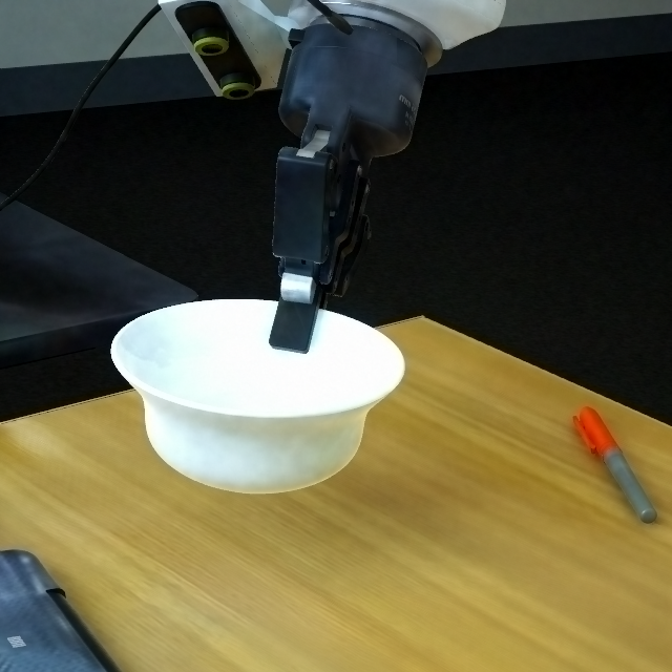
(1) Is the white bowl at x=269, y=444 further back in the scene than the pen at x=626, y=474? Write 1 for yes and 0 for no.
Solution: 0
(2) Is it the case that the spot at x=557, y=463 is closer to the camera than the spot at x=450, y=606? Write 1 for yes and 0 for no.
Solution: 0
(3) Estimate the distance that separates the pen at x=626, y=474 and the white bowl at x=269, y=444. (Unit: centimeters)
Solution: about 25.9 cm
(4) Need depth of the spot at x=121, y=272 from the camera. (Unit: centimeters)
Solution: about 152.0 cm
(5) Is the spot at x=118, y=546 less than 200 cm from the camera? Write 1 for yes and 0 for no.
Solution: 1
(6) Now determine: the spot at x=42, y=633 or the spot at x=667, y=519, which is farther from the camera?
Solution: the spot at x=667, y=519
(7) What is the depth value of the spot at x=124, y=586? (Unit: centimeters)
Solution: about 107.2 cm
